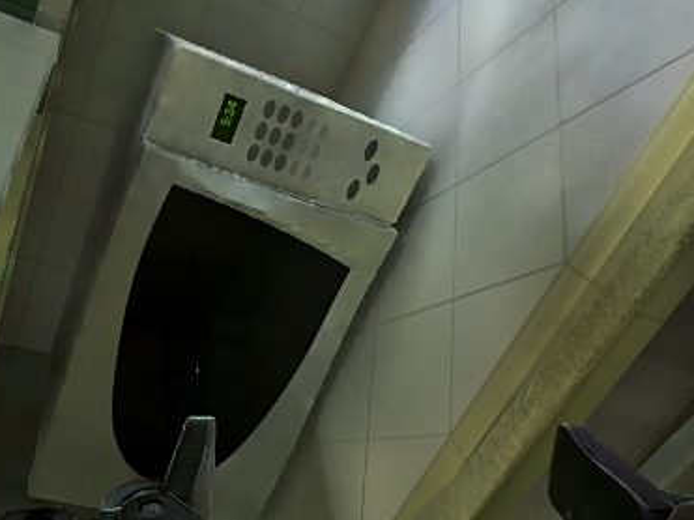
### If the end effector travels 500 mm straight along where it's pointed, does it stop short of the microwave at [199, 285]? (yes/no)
No

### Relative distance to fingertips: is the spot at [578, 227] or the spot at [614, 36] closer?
spot at [578, 227]

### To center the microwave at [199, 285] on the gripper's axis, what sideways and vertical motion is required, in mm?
96 left, then 41 down

